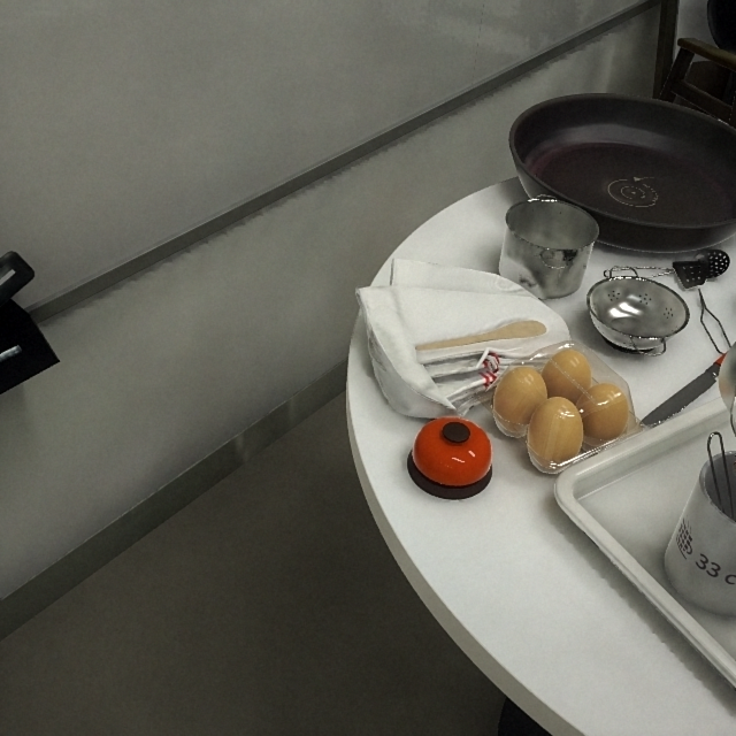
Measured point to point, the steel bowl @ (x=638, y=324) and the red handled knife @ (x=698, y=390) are 9.9 centimetres apart.
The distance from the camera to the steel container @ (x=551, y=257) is 96.2 centimetres.
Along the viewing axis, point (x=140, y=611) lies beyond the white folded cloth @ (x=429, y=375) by 67.3 centimetres.
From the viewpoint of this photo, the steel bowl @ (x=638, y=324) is 96.5 centimetres away.
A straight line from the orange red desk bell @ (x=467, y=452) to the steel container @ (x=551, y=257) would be 27.8 centimetres long.
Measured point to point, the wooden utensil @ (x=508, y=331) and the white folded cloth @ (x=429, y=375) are 10.7 centimetres apart.
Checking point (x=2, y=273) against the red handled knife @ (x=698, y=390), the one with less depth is the red handled knife @ (x=698, y=390).
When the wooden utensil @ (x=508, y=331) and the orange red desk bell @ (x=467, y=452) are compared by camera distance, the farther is the wooden utensil.
